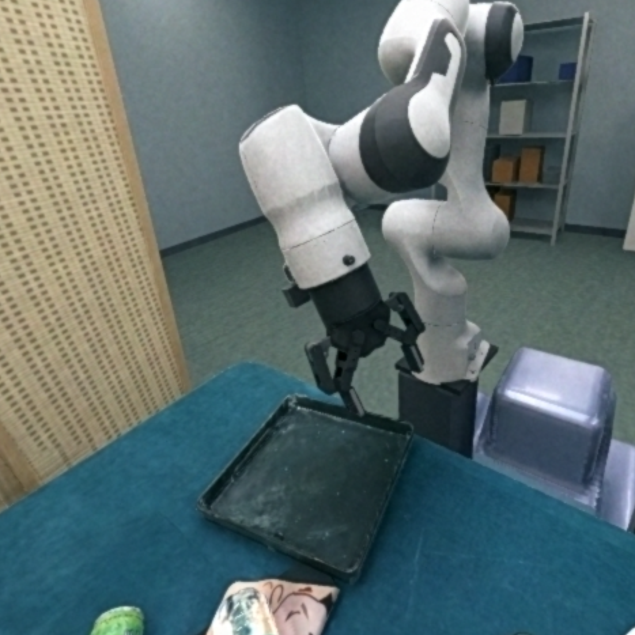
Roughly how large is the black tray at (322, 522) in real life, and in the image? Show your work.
Physical size ≈ 28.5 cm
Opposite edges: (273, 551), (332, 402)
Size in pixels = √((332 − 273)² + (551 − 402)²) = 160 px
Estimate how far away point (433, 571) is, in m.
0.54
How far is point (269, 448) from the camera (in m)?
0.75
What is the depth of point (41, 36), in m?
0.78
